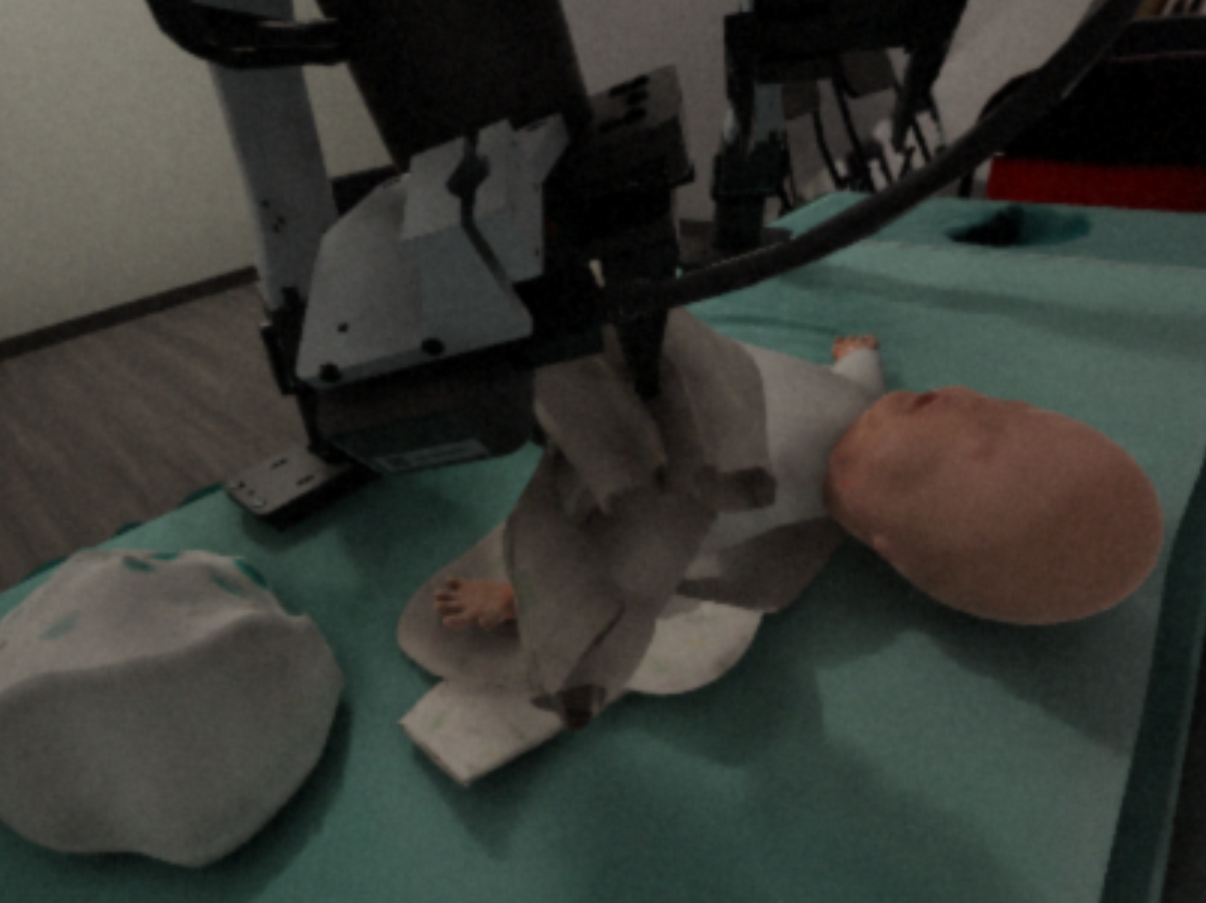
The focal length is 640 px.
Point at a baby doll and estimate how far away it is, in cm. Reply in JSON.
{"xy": [1030, 551], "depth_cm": 28.9}
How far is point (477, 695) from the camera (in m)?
0.332
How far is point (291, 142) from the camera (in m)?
0.370
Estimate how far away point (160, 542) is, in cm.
48.5
